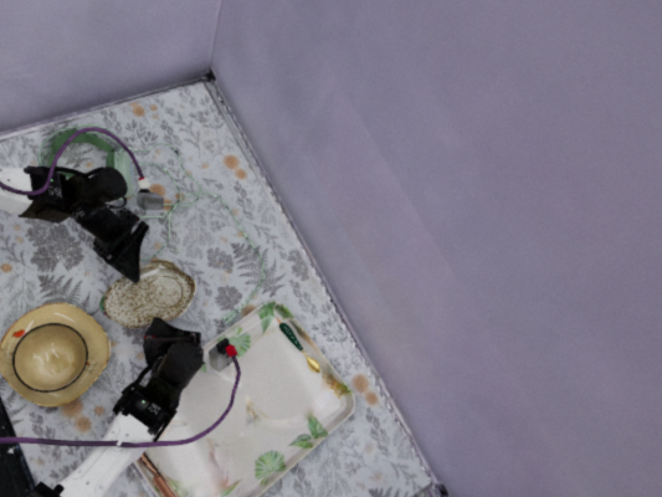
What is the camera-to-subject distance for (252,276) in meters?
1.304

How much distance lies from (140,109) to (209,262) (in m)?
0.429

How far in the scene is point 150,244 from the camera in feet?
4.112

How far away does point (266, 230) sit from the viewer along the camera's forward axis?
1360 millimetres

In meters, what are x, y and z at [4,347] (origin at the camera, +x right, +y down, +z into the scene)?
(-0.631, 0.191, 1.052)

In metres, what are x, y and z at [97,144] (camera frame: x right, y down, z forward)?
(-0.538, -0.239, 1.280)

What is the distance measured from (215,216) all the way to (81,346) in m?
0.427

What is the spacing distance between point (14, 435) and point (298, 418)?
0.559m

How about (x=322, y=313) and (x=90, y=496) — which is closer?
(x=90, y=496)

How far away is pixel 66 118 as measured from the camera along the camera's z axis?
132.0 cm

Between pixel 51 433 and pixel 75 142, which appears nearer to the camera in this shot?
pixel 51 433

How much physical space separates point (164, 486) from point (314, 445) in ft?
1.015

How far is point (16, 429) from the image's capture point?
1029 millimetres

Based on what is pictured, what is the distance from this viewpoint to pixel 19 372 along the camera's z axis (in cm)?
100.7

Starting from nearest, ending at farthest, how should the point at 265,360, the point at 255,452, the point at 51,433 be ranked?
the point at 51,433
the point at 255,452
the point at 265,360

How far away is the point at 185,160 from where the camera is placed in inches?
53.61

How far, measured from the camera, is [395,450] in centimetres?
125.8
